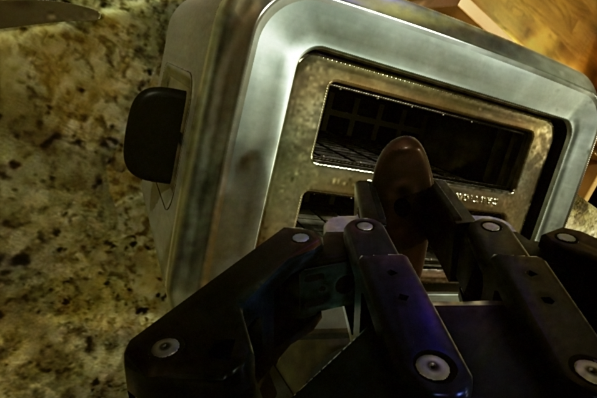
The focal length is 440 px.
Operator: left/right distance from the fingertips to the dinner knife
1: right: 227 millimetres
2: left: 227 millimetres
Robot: 2
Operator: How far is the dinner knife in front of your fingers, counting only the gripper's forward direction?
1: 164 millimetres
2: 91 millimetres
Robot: 1
